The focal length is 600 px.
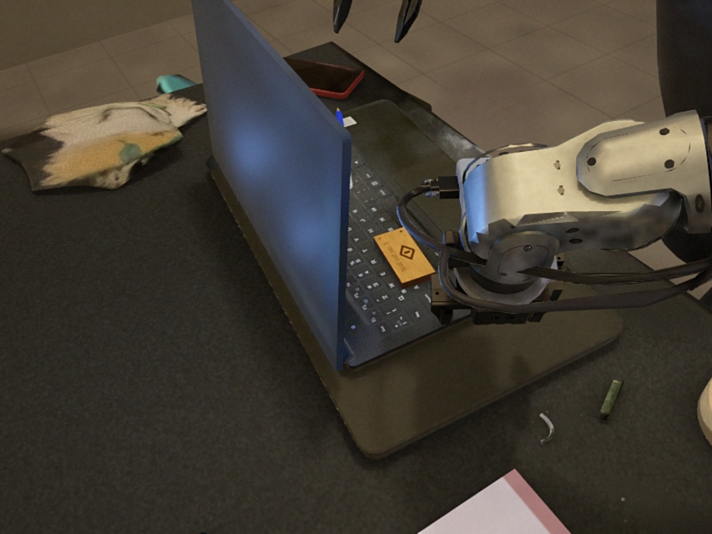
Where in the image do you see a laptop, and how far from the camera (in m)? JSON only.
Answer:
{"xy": [285, 120], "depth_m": 0.431}

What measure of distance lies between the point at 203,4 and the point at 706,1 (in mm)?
434

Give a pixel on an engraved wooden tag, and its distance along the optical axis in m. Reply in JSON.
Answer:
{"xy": [397, 247], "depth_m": 0.577}

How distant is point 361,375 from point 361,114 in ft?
1.26

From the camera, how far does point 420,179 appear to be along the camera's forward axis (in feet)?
2.17

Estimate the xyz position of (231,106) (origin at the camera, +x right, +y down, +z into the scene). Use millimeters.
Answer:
(-117, -151, 567)

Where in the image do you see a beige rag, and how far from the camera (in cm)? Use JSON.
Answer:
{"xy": [49, 148], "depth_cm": 79.4}

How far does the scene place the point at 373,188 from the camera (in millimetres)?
657

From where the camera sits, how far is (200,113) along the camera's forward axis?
850 mm

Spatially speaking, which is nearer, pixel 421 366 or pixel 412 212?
pixel 421 366

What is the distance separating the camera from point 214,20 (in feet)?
1.75

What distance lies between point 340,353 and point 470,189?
0.21 meters

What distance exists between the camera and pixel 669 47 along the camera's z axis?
0.57 metres

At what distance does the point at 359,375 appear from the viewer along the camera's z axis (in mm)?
509

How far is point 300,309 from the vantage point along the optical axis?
1.778 feet

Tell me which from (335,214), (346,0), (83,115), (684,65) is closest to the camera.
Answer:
(335,214)

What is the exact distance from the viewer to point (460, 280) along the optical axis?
38.2 centimetres

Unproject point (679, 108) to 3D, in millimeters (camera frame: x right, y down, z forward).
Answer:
(332, -163, 612)

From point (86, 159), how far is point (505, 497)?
62.6 centimetres

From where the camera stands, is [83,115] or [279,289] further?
[83,115]
